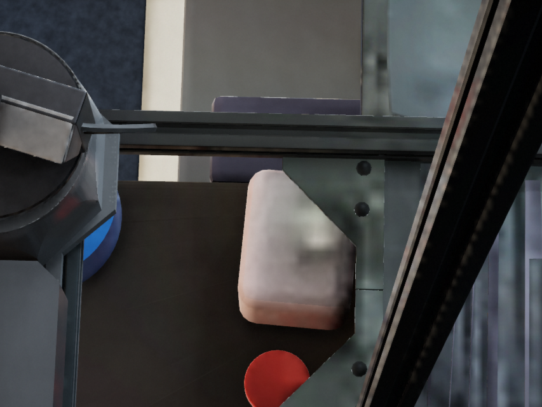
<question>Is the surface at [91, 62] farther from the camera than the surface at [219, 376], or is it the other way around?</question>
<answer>surface at [91, 62]</answer>
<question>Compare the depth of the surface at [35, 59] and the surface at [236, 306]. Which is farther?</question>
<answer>surface at [236, 306]</answer>
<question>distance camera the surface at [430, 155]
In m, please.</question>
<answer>1.07</answer>
